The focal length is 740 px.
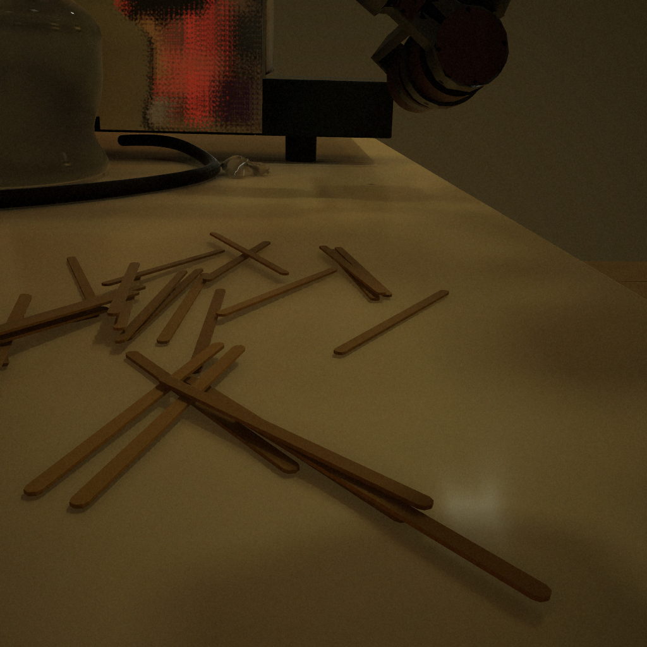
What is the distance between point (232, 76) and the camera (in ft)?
2.87

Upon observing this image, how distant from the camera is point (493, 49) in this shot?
1.985 feet

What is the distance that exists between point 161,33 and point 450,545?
82.1 centimetres

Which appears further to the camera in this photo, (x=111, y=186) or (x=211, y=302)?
(x=111, y=186)

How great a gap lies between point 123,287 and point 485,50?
40.8cm

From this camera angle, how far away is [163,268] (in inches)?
15.34

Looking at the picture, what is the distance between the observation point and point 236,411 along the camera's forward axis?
22.0 cm

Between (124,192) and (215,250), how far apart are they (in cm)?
22.9

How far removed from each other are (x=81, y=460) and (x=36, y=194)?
43.1 cm

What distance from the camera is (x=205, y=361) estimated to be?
264 mm

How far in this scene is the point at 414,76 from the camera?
64.8 centimetres

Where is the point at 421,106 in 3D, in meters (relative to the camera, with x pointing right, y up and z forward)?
(0.092, 0.205, 0.697)

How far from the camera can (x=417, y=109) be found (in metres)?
0.72

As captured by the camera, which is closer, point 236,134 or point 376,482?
point 376,482

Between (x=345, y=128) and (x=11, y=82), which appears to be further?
(x=345, y=128)

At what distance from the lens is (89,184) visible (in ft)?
2.00

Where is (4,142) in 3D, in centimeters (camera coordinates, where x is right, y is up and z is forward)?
(-28.3, 16.0, 65.3)

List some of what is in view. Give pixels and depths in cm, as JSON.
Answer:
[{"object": "loose wooden stick", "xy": [75, 309], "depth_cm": 30.2}, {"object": "black hose", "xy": [213, 169], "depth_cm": 75.7}]
